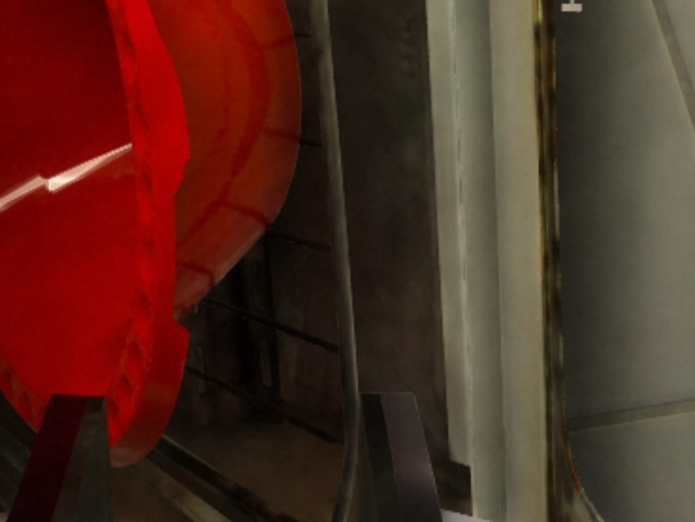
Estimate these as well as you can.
- camera-to-red bowl at (64, 210) distance (inches): 11.5
- camera-to-point at (266, 487) distance (inches): 12.0
- camera-to-point at (161, 441) distance (inches): 12.8
- camera-to-point at (238, 121) distance (inches): 8.5
